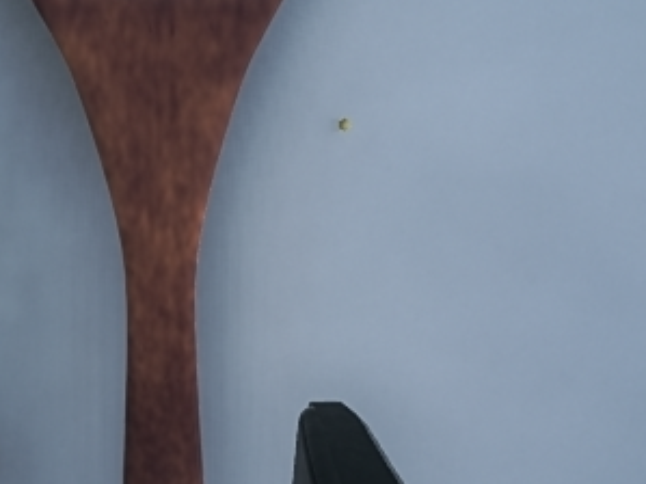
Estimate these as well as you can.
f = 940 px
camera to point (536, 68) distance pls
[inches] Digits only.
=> 4.4
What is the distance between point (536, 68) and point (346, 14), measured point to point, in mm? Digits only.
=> 23
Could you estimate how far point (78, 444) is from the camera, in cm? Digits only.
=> 12.4
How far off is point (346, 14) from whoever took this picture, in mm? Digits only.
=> 107
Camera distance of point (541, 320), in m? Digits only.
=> 0.125
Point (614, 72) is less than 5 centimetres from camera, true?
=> No.
